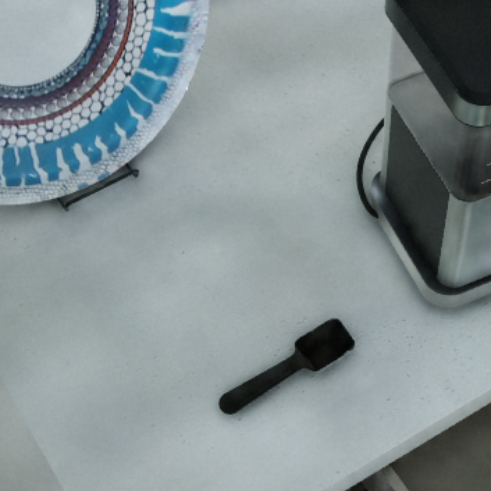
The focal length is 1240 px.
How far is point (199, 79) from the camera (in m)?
1.487
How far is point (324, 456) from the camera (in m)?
1.215
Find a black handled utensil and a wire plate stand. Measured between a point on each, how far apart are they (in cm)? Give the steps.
Black handled utensil: pixel (331, 344), depth ≈ 127.5 cm
Wire plate stand: pixel (85, 195), depth ≈ 136.1 cm
Gap in the image plane ≈ 30.9 cm
Depth gap = 136.1 − 127.5 = 8.6 cm
Straight-line distance = √(gap in the image plane² + depth gap²) = √(30.9² + 8.6²) = 32.1 cm
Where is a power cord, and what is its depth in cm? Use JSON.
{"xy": [358, 173], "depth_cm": 136.0}
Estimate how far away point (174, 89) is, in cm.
141.1
